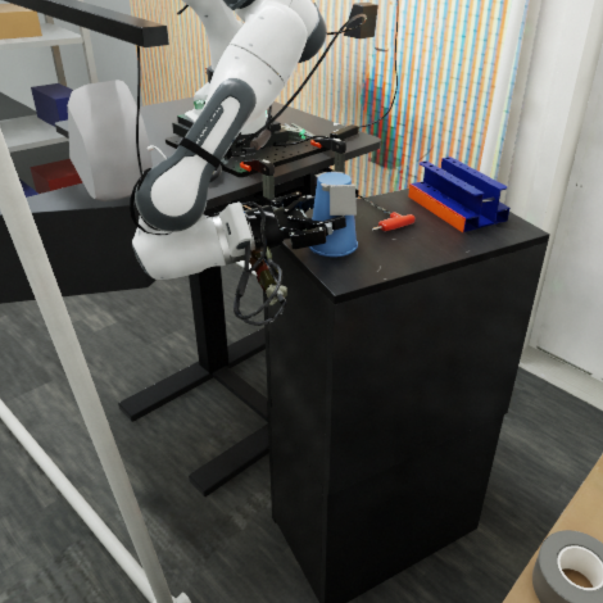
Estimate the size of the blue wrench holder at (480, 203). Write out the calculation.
Actual span ≈ 20.6 cm
Edges: (423, 177), (506, 220)
Span in pixels = √((506 - 423)² + (220 - 177)²) = 93 px
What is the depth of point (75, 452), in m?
1.852
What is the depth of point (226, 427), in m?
1.971
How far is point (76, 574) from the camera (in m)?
1.520
